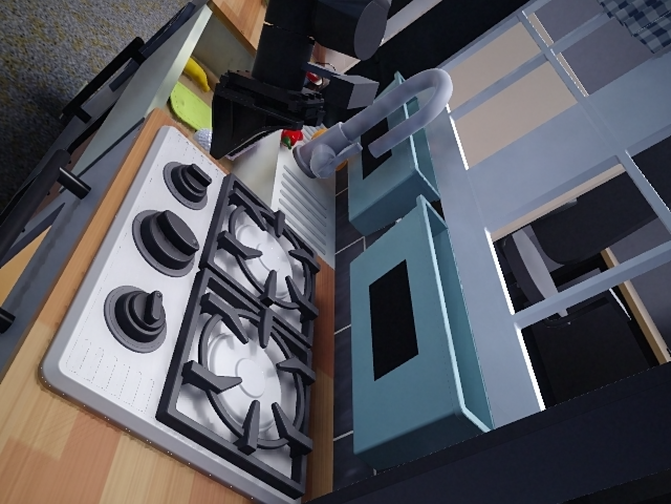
**camera to the knob at 141,324 distance pls
Roughly is fine. Reply in plain English.**
Close to 0.37 m.

**Quick one: the surface at 647,405 or the tap lever at 328,163, which is farther out from the camera? Reply in plain English.**
Farther: the tap lever at 328,163

**Of the yellow toy at 190,68 and the surface at 362,478, which lies nearer to the camera? Reply in plain English.**
The surface at 362,478.

**Compute the depth of the surface at 580,200 in camera coordinates. Roughly is fine. Reply in plain English.**
Around 2.10 m.

